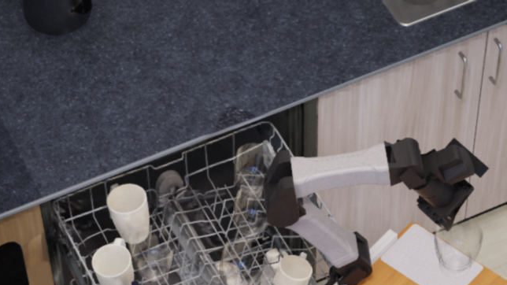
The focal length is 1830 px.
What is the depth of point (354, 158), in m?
3.428
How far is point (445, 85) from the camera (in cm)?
412.1
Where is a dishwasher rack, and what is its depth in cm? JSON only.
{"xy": [202, 261], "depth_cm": 393.8}
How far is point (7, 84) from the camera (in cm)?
393.2
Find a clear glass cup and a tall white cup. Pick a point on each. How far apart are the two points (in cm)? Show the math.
Clear glass cup: pixel (467, 233), depth ~ 364.3 cm
Tall white cup: pixel (126, 212), depth ~ 398.1 cm
Difference across the image ~ 69.2 cm
Depth difference = 398.1 - 364.3 = 33.8 cm
Total distance = sqrt(difference across the image**2 + depth difference**2) = sqrt(69.2**2 + 33.8**2) = 77.0 cm
